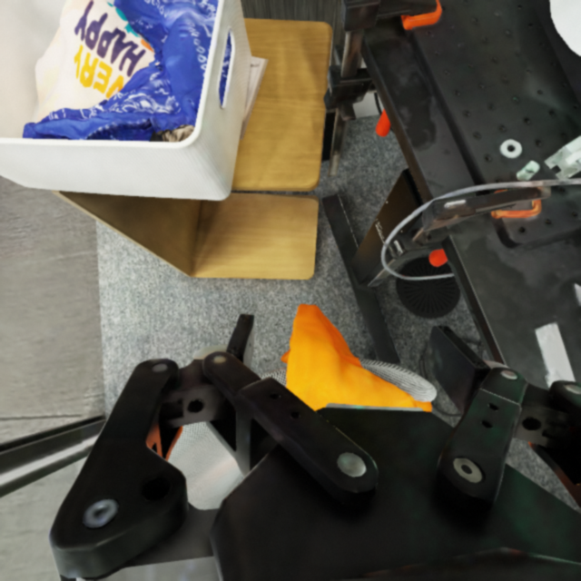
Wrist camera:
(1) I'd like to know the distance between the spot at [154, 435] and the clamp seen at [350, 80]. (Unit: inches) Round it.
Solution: 18in
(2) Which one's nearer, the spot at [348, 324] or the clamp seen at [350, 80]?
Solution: The clamp seen at [350, 80]
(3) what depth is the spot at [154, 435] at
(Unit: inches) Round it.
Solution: 3in
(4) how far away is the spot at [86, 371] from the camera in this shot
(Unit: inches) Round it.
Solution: 45in
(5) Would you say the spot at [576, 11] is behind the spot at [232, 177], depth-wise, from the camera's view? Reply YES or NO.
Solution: NO
